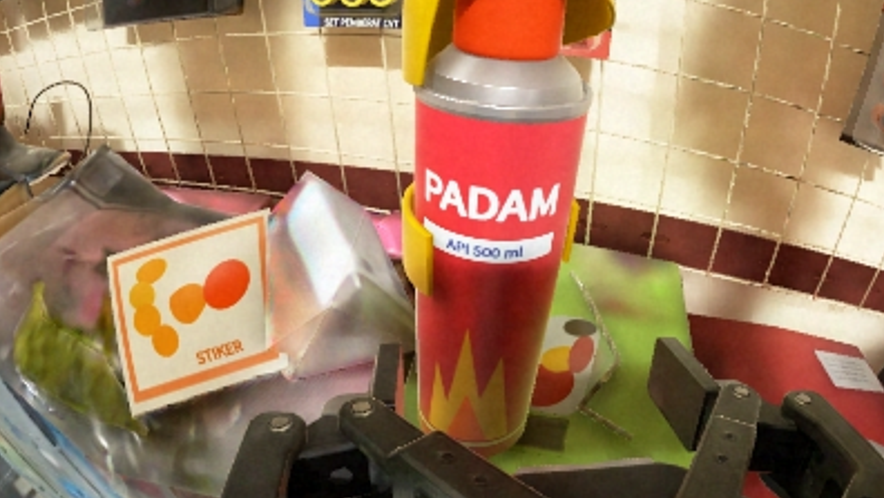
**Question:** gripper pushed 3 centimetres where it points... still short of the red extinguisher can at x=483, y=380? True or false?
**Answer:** false

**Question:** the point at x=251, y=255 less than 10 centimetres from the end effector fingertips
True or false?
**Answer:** false

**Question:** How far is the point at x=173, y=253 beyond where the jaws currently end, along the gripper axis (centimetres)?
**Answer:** Something like 15.3 centimetres.

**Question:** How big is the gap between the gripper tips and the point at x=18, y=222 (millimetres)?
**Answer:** 413 millimetres from the fingertips.

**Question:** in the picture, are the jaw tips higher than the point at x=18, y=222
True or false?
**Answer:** False.

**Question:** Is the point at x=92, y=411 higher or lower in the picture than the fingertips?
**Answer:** The point at x=92, y=411 is lower in the picture.

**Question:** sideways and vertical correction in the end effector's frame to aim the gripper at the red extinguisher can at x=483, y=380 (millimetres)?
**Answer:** You'd move 13 millimetres to the left and 22 millimetres down.

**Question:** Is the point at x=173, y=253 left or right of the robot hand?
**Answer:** Left, I think.

